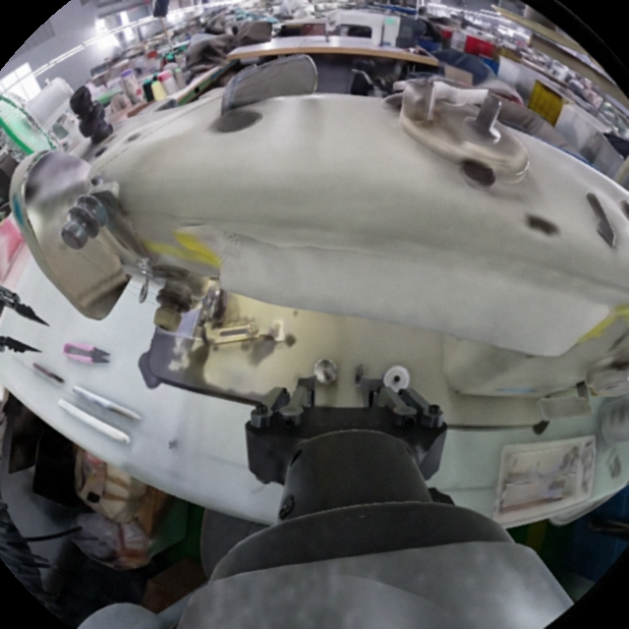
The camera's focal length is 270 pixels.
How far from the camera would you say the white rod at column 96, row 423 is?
234 millimetres.

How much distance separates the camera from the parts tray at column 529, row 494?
201 millimetres.

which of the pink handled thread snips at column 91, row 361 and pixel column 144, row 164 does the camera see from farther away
The pink handled thread snips at column 91, row 361.

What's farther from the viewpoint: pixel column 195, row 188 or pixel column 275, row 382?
Pixel column 275, row 382.

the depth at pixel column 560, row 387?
195 millimetres.

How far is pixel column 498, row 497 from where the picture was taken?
198 millimetres.

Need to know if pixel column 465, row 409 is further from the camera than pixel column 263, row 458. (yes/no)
Yes.

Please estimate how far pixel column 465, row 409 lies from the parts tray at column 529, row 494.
154 millimetres.

